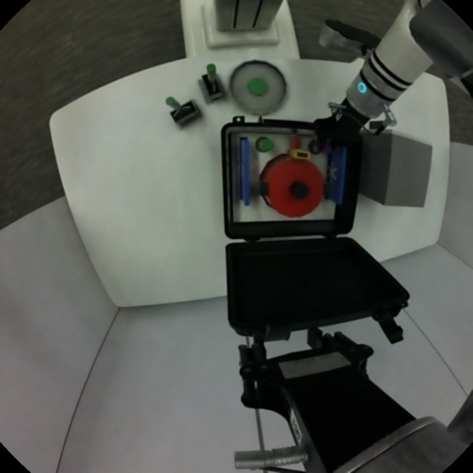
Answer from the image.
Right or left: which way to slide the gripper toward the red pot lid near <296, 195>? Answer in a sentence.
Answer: From the hand's current position, the red pot lid near <296, 195> is to the right.
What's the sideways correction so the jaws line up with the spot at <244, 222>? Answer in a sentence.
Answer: Taken left-right from the claw, the spot at <244, 222> is located 17 mm to the left.
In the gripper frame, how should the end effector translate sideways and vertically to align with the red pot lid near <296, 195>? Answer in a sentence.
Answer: To center the red pot lid near <296, 195> on the tool axis, the gripper moves 69 mm to the right and 180 mm up.
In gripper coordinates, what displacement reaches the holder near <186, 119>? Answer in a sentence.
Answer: In the end effector's own frame, reaching the holder near <186, 119> takes a move of 142 mm to the left, 353 mm up and 203 mm forward.
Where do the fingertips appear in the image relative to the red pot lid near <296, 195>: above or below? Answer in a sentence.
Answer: In the image, the fingertips are below the red pot lid near <296, 195>.
